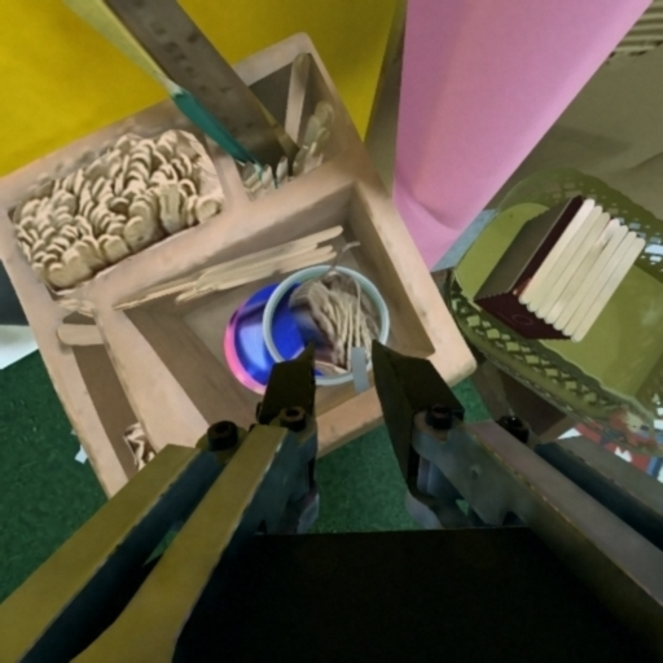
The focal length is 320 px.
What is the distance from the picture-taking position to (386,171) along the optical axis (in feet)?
0.990

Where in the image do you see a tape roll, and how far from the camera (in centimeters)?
(310,271), 23.0 centimeters

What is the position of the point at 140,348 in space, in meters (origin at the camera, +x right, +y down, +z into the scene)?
(-0.093, 0.009, 0.159)

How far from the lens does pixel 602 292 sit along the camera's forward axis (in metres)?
0.282

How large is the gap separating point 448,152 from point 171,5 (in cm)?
10.4

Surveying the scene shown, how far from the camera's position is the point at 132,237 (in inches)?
6.15

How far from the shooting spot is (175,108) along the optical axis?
0.163m

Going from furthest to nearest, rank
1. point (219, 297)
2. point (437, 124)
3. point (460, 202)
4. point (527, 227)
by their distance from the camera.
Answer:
1. point (527, 227)
2. point (219, 297)
3. point (460, 202)
4. point (437, 124)

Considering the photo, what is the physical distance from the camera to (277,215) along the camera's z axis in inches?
6.41

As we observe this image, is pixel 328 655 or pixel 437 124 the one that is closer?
pixel 328 655

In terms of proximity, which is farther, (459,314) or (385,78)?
(459,314)

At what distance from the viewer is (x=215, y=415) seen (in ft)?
0.574

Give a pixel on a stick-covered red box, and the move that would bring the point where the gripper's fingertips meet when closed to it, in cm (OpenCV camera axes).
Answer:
(548, 294), offset (18.3, -3.7, 14.8)

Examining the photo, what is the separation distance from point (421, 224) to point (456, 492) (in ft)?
0.554

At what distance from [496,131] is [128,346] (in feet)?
0.575

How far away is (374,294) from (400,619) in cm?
19.8

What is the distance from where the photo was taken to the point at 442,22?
0.078 meters

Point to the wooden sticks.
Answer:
(224, 275)

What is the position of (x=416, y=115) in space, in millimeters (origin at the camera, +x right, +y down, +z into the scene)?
(30, -77, 115)

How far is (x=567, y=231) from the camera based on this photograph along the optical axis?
0.926 feet
